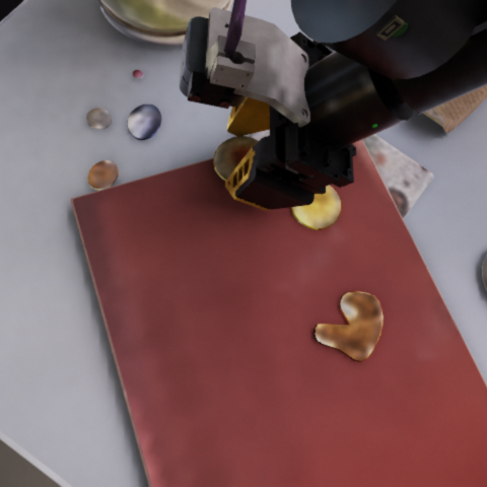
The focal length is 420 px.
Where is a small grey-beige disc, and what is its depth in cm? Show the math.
Pixel: (98, 115)
Edge pixels: (86, 118), (111, 118)
Apparent span = 111 - 86 = 25 px
True span ≈ 2.2 cm
Distance from the camera = focal length × true span / apparent span = 420 × 2.2 / 25 = 37.0 cm
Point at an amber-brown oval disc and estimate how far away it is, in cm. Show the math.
Pixel: (98, 181)
Edge pixels: (91, 186), (114, 163)
Apparent span = √((114 - 91)² + (186 - 163)²) = 33 px
True span ≈ 2.9 cm
Distance from the camera = focal length × true span / apparent span = 420 × 2.9 / 33 = 36.9 cm
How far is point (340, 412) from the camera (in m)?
0.30
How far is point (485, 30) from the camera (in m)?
0.19
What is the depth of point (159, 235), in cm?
33.8
